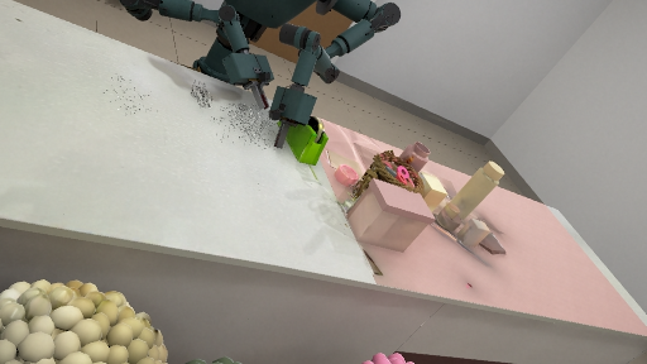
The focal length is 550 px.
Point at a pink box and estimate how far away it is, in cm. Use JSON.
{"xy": [375, 233], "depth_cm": 132.8}
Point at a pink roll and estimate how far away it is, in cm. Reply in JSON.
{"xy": [346, 175], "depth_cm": 150.0}
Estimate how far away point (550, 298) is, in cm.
171.1
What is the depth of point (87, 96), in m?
1.16
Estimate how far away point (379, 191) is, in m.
1.30
